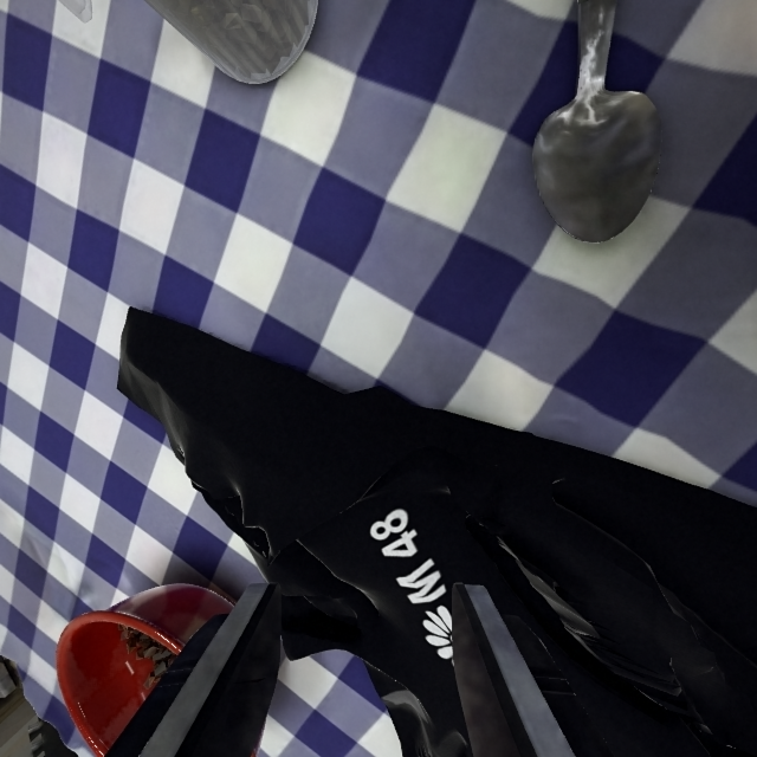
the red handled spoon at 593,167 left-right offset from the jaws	right 9.2 cm
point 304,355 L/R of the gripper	left
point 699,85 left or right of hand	right
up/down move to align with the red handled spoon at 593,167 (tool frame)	up 14.5 cm
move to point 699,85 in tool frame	right 12.7 cm, up 17.1 cm, forward 4.2 cm
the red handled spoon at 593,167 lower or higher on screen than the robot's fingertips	higher
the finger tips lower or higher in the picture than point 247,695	higher
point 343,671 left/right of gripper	left
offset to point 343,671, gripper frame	left 2.3 cm, down 16.0 cm, forward 14.1 cm
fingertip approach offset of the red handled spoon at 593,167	5.0 cm
